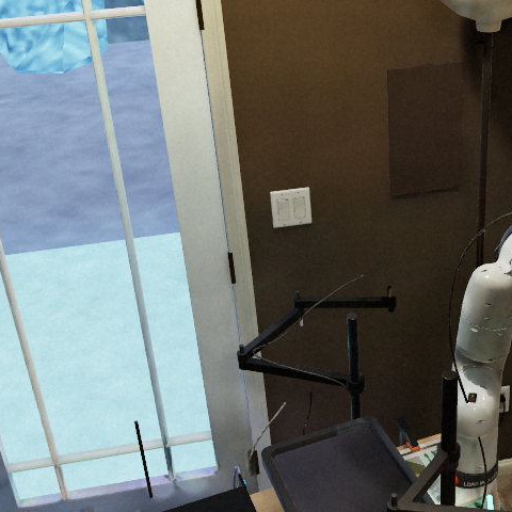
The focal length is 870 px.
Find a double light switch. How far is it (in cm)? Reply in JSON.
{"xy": [274, 195], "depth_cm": 247.2}
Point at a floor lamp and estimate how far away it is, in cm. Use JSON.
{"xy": [488, 21], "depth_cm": 207.8}
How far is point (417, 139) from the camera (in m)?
2.47
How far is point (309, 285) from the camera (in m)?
2.64
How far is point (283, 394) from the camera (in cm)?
281.3
